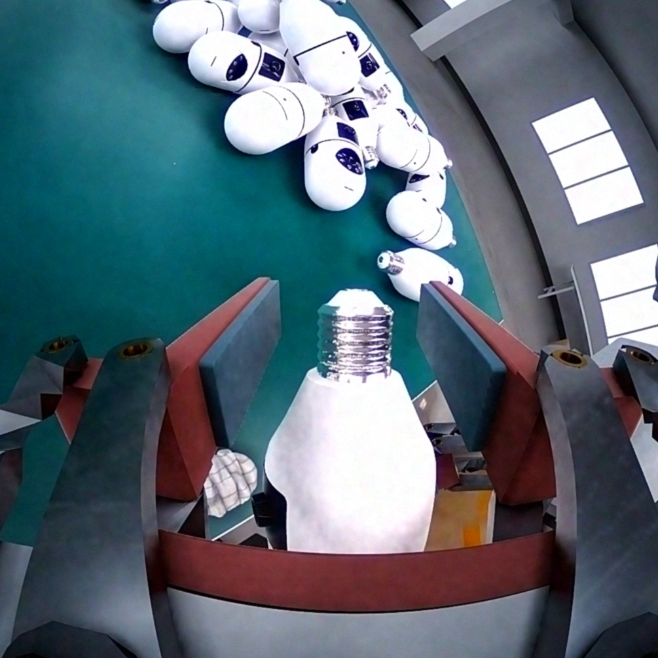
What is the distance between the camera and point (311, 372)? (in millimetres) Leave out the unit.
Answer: 109
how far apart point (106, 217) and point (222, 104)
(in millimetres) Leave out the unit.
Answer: 194
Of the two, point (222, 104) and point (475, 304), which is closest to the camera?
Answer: point (222, 104)
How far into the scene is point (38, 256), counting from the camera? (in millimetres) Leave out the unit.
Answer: 159
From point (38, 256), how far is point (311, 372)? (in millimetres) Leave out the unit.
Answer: 205
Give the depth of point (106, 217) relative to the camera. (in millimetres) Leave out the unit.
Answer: 197
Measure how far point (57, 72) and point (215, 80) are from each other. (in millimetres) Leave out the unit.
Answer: 165
